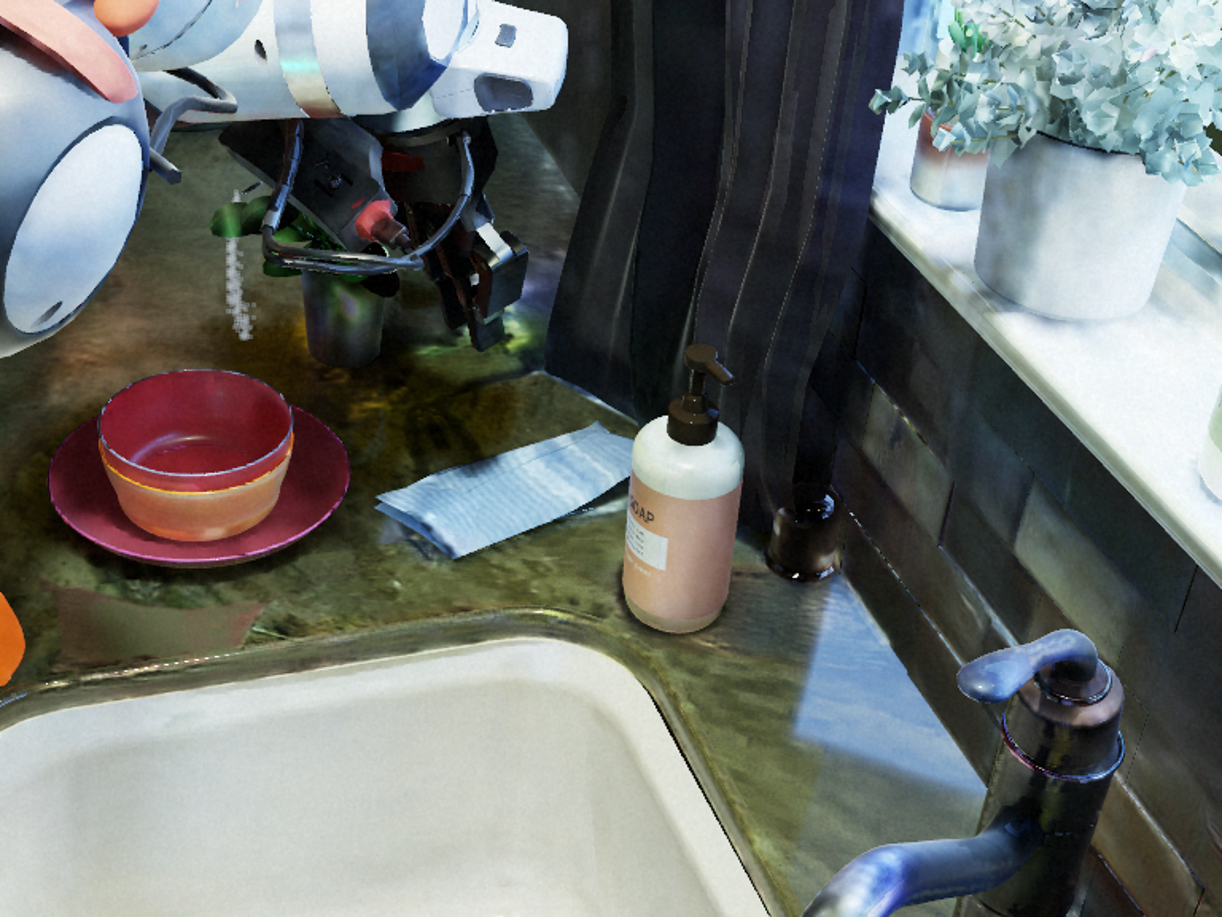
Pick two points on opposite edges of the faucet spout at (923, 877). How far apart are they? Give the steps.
Real size ≈ 2.2 cm
Edge pixels: (912, 842), (931, 900)
Size in the image = √((931 - 912)² + (900 - 842)²) = 61 px
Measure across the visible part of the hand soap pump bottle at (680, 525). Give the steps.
Real size ≈ 6.4 cm
Edge pixels: (627, 519), (734, 532)
Size in the image = √((734 - 627)² + (532 - 519)²) = 108 px
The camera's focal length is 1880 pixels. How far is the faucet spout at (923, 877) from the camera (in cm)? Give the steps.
Depth = focal length · real size / size in the image = 1880 · 2.2 / 61 = 67.8 cm
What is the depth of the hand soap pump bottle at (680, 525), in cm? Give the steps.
Depth = focal length · real size / size in the image = 1880 · 6.4 / 108 = 111.4 cm
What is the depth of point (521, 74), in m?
1.013
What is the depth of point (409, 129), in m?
1.034
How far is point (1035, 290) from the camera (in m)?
0.927
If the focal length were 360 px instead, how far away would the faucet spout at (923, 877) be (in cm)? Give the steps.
Depth = focal length · real size / size in the image = 360 · 2.2 / 61 = 13.0 cm
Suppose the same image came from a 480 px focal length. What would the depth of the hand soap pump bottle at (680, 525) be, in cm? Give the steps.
Depth = focal length · real size / size in the image = 480 · 6.4 / 108 = 28.4 cm
